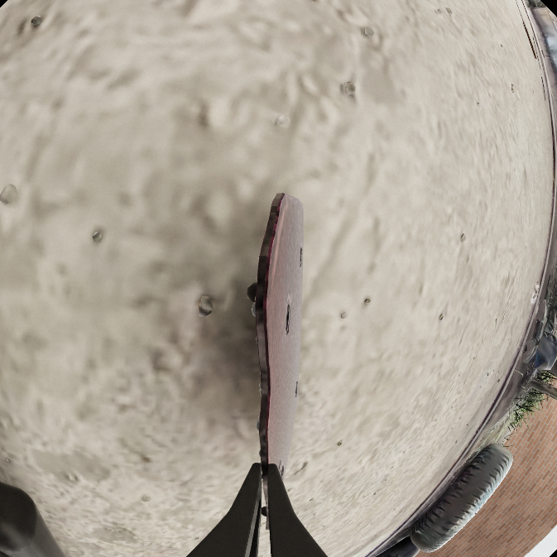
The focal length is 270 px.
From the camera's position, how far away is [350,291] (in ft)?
0.847

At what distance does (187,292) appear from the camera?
0.625ft

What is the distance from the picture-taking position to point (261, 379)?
0.085 meters

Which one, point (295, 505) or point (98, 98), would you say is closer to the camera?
point (98, 98)

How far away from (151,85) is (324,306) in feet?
0.776

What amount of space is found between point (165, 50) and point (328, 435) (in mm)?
441

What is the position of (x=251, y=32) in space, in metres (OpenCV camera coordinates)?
(-0.022, -0.206, 0.157)

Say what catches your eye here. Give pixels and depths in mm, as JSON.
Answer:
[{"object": "dark maroon metal plate", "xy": [276, 317], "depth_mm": 93}]

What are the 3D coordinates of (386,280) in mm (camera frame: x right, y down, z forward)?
(118, 2, 278)

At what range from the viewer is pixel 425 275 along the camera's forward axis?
0.311 meters

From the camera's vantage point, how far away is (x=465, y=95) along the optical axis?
0.955ft

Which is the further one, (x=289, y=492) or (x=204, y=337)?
(x=289, y=492)

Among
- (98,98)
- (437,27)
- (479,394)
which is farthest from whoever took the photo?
(479,394)

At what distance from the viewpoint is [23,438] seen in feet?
0.461

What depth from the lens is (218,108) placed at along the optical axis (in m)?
0.167

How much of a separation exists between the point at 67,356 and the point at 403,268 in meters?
0.343

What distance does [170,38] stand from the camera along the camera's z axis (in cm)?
13.4

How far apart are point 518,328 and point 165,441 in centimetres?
111.1
